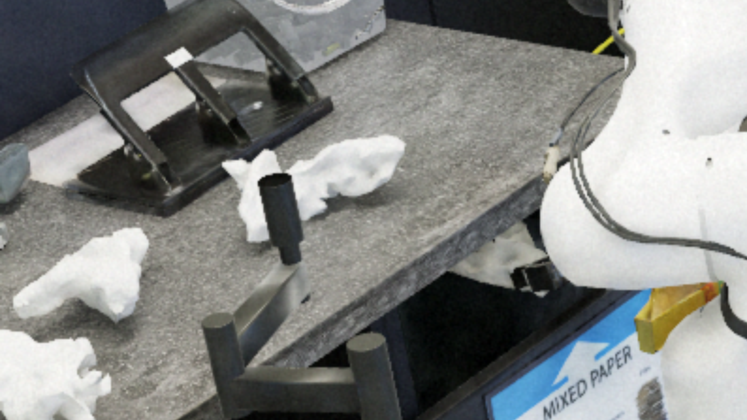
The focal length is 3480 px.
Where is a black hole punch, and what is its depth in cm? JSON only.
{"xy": [185, 138], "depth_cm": 362.6}
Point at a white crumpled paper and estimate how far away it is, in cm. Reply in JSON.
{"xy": [106, 287], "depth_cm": 324.2}
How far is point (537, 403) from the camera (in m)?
3.540
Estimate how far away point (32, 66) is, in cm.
376.1
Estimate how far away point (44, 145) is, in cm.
370.8
